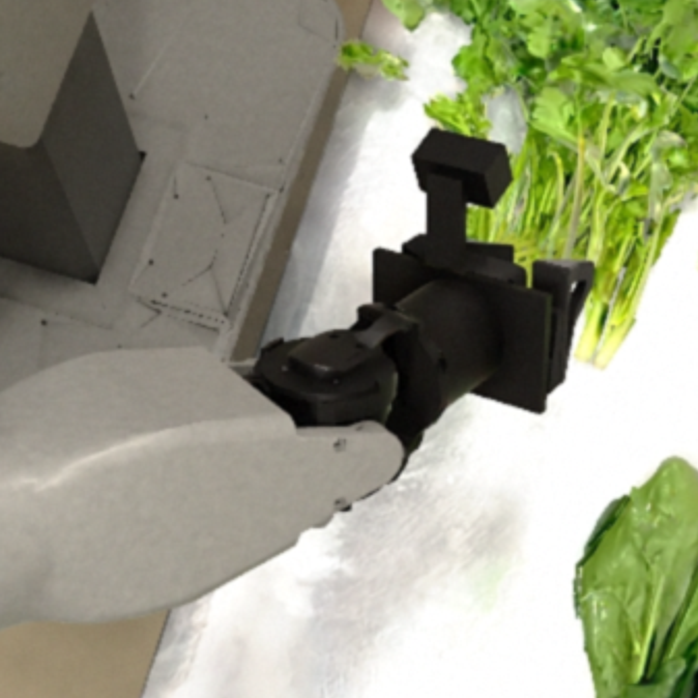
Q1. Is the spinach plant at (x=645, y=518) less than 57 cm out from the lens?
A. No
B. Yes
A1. A. No

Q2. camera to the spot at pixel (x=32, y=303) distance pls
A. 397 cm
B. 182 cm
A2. B. 182 cm

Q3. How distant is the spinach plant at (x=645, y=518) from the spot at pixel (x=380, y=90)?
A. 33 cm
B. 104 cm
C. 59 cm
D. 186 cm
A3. A. 33 cm

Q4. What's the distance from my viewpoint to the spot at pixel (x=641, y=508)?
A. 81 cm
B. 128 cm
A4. B. 128 cm

